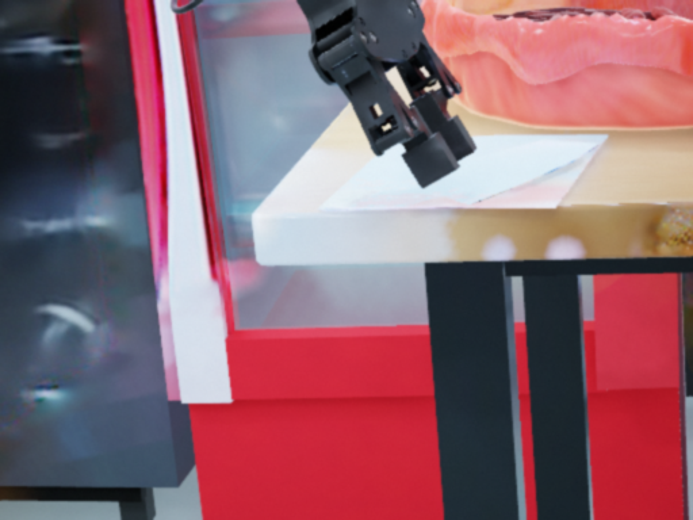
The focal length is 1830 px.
1. Does pixel x=554, y=88 fall at a range of less than 0.62 m from the camera?
no
2. Distance, pixel x=515, y=113 to pixel x=554, y=88?
The estimated distance from pixel x=554, y=88 to pixel x=515, y=113 is 0.03 m.
3. Guess how far pixel x=183, y=71 is from the lens.
The depth of pixel x=183, y=71 is 1.91 m.
4. How far into the scene is pixel x=674, y=127, counting from the camera?
In camera coordinates, pixel x=674, y=127 has a depth of 0.92 m.
5. Does pixel x=184, y=2 fall at a range of less than 0.9 m from the camera?
no
6. Please compare pixel x=515, y=113 and pixel x=348, y=333 and say which is nearer to the camera.
Between pixel x=515, y=113 and pixel x=348, y=333, the one more in the foreground is pixel x=515, y=113.
7. How far does pixel x=163, y=295 lie from the point of view of this shot?
In this image, the depth of pixel x=163, y=295 is roughly 2.01 m.
